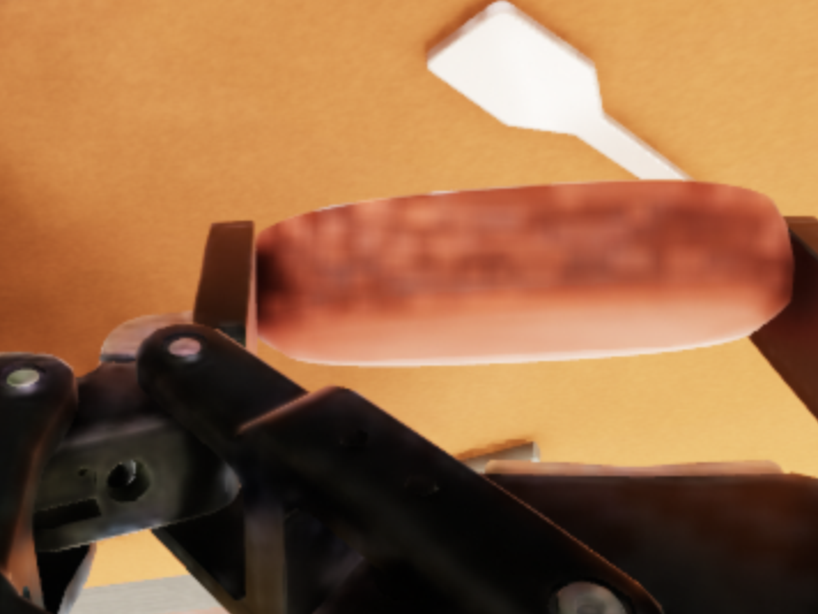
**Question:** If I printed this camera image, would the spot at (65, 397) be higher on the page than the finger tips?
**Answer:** No.

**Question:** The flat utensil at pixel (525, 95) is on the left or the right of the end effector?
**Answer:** For the flat utensil at pixel (525, 95), it's right.

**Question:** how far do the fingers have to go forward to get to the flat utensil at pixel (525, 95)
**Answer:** Estimated 2.1 in.

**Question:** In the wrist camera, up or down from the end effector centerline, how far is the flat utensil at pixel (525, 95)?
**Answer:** Go 0.4 in up.

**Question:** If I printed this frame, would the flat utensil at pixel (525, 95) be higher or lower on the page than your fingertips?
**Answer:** In the frame, the flat utensil at pixel (525, 95) appears higher than the fingertips.

